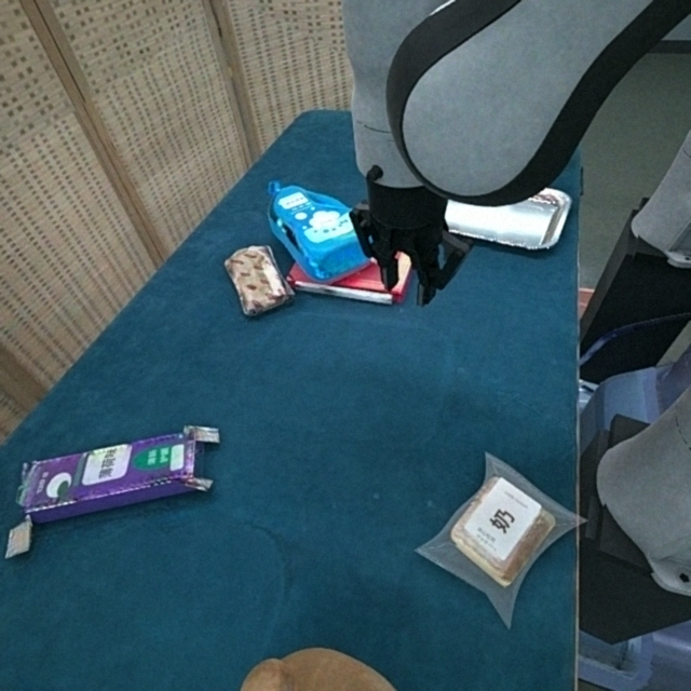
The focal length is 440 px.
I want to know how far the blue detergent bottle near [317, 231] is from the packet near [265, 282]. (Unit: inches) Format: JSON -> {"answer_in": 4.8}
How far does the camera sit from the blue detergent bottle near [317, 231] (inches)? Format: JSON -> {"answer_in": 27.5}
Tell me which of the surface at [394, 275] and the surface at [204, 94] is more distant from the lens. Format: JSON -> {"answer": "surface at [204, 94]"}
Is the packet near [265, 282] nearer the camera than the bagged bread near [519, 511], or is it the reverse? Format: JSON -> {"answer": "bagged bread"}
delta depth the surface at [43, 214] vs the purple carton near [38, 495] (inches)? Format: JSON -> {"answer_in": 14.9}
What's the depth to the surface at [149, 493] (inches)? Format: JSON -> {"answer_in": 20.1}
